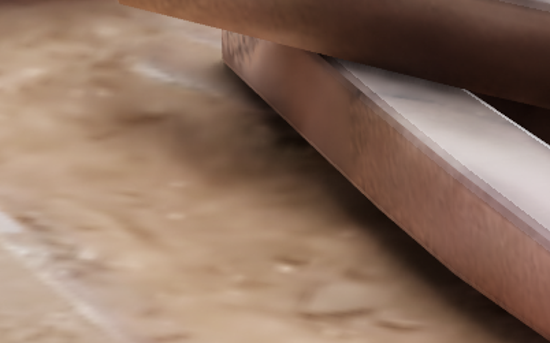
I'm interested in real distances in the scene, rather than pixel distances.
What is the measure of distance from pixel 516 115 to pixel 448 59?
20 millimetres

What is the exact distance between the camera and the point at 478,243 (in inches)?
18.39

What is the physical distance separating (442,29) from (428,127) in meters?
0.02

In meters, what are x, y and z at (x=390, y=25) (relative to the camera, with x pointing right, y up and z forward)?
(0.019, 0.024, 0.506)

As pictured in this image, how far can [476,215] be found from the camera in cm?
46.6

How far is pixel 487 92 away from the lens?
498 millimetres

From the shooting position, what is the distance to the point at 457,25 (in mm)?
497

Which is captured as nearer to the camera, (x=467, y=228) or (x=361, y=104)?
(x=467, y=228)

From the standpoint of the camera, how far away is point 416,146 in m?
0.48

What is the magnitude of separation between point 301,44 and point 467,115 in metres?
0.04

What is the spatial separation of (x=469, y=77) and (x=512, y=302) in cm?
5.3

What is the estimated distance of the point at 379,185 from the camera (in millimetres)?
501

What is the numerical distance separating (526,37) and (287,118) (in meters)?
0.07

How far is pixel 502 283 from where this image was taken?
461 millimetres

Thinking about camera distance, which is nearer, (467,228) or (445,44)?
(467,228)

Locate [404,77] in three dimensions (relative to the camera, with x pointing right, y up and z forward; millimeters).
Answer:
(21, 16, 509)

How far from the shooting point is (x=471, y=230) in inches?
18.44

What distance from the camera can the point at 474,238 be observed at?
46.8 centimetres

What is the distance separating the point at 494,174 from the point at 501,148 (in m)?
0.01

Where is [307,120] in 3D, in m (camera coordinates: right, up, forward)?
(0.006, 0.009, 0.531)
